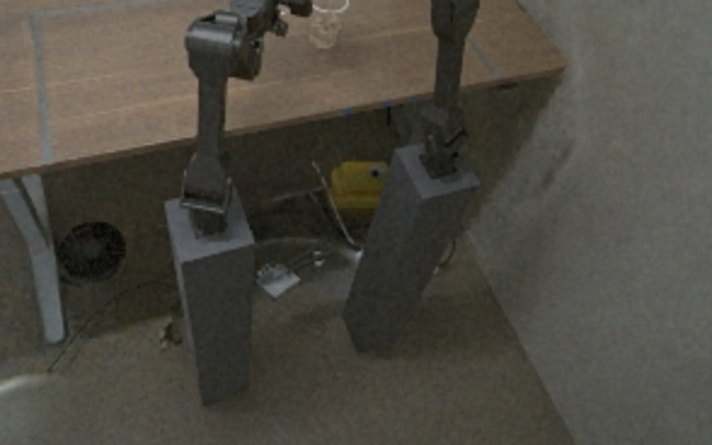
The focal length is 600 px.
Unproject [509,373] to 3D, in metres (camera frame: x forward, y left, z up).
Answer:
(2.019, -0.496, -0.487)

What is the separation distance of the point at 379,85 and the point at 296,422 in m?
1.030

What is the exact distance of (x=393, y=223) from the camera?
1.426 m

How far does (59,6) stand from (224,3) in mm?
395

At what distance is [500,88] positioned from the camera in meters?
1.517

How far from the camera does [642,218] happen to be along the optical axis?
1.463 m

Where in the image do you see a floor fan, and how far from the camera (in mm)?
(88, 259), 1936 mm

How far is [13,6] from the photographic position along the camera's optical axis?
1.375 metres

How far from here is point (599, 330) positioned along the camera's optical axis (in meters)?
1.699

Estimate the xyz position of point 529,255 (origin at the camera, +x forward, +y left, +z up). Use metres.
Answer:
(1.921, -0.539, -0.099)

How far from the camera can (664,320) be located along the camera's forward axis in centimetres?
147.7

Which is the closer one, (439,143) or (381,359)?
(439,143)

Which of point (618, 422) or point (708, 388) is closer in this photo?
point (708, 388)

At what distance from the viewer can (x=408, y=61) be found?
1.477 metres

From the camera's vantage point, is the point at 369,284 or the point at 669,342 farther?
the point at 369,284

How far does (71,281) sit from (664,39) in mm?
1814

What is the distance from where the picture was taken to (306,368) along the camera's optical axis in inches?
75.45

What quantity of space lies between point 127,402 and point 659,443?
4.740 ft
